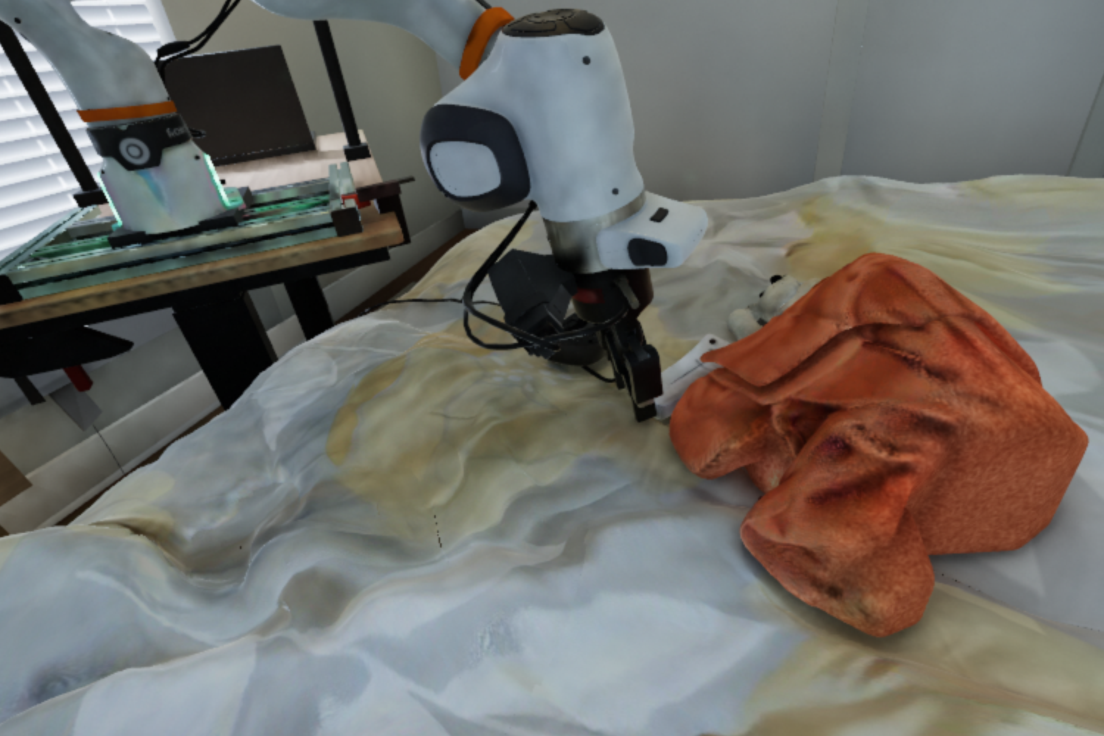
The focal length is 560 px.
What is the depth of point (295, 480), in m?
0.520
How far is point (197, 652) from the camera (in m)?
0.386
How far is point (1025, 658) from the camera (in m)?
0.357
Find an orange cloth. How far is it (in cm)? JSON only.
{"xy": [941, 405], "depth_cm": 37.6}
